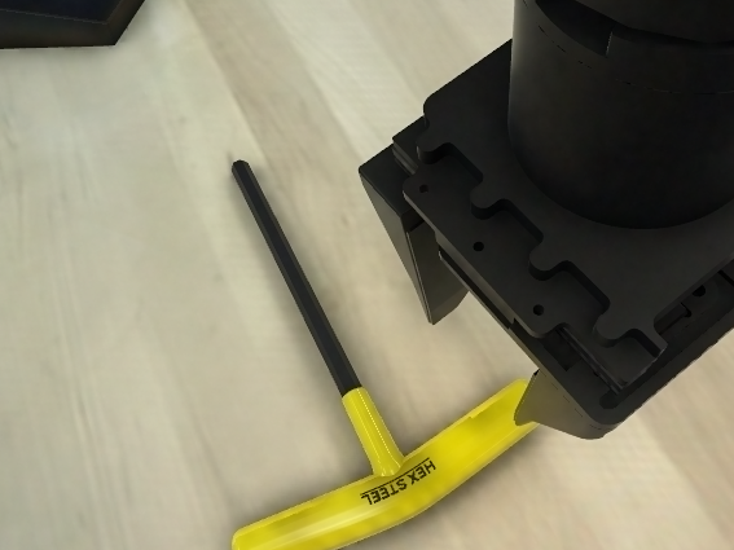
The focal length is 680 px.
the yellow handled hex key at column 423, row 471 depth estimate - 10 inches.
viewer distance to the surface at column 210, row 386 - 12 inches.
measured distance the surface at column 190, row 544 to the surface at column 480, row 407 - 5 inches.
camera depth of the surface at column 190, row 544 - 10 inches.
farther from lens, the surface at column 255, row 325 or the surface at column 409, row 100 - The surface at column 409, row 100.
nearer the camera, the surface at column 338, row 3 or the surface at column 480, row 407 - The surface at column 480, row 407.
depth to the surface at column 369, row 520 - 10 inches.
